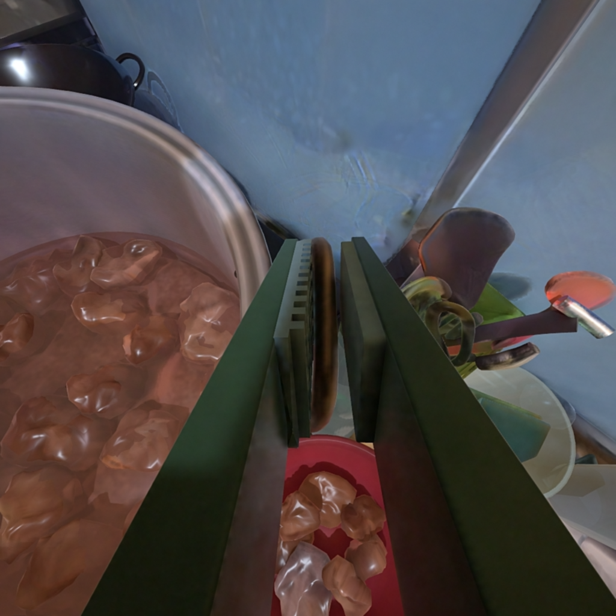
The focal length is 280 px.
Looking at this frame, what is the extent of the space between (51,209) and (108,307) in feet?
0.30

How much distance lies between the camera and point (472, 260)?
225mm

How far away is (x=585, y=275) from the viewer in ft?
0.58

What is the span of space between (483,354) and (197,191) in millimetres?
278

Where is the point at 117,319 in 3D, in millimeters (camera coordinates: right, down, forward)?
(-147, 9, 212)

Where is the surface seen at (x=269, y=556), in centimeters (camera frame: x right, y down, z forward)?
(-0.4, 2.8, 3.1)

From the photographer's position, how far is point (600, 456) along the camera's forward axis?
1.125 ft

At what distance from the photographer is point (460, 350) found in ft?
0.75

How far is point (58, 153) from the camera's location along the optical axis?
18.0 centimetres

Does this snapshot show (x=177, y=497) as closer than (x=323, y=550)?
Yes

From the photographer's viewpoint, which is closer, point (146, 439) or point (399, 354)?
point (399, 354)

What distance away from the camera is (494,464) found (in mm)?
21

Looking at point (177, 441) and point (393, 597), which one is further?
point (393, 597)

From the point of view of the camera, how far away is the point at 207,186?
13.6 centimetres

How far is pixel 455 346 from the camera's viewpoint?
304 millimetres

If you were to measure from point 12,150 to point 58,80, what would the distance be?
0.50m

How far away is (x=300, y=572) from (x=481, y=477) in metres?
0.35
